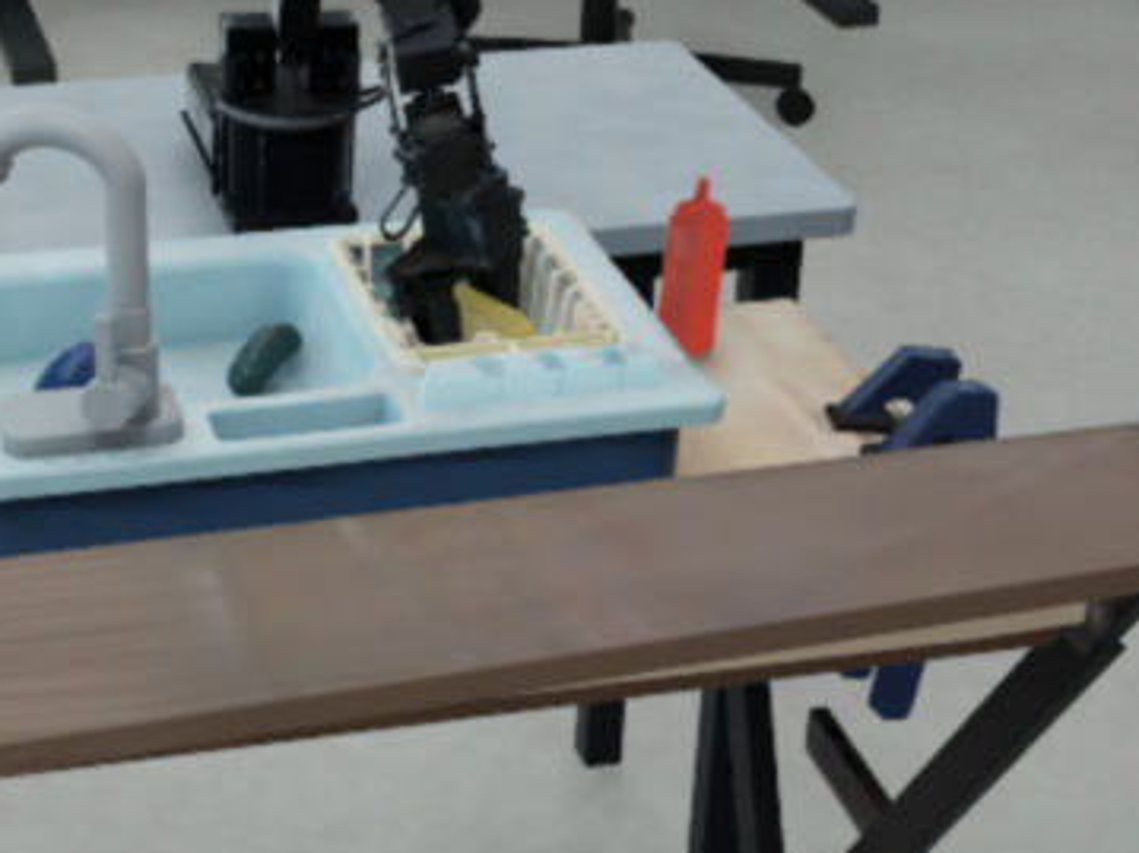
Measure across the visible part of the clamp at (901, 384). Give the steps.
True size ~ 7.6 cm
Edges: (839, 431), (949, 348)
Size in pixels = sqrt((949 - 839)**2 + (431 - 348)**2) = 138 px
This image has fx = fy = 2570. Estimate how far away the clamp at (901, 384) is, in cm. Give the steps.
Distance from the camera = focal length * true size / size in pixels = 2570 * 7.6 / 138 = 141.5 cm
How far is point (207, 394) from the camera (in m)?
1.406
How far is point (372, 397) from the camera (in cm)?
128.5
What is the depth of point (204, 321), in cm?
145.5
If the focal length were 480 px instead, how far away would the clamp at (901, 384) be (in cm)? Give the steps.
Distance from the camera = focal length * true size / size in pixels = 480 * 7.6 / 138 = 26.4 cm
